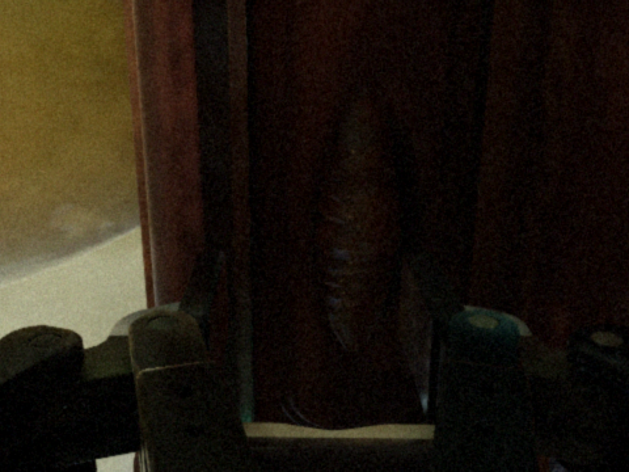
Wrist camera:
What depth does the camera see the spot at (x=602, y=51) at? I need it in millimeters.
=> From where the picture was taken, the spot at (x=602, y=51) is about 185mm away.
distance camera the spot at (x=206, y=458)
I need it in millimeters.
=> The depth of the spot at (x=206, y=458) is 78mm.
How much farther away does the spot at (x=544, y=337) sit than the spot at (x=39, y=382)? I need it in millimeters.
=> From the camera, the spot at (x=544, y=337) is more distant than the spot at (x=39, y=382) by 116mm.
What's the camera's distance to the spot at (x=537, y=409)? I need it in millimeters.
=> In this image, the depth of the spot at (x=537, y=409) is roughly 121mm.
what's the real distance the spot at (x=206, y=458) to the spot at (x=586, y=186)
I need it in millimeters.
=> The segment joining the spot at (x=206, y=458) and the spot at (x=586, y=186) has a length of 151mm.
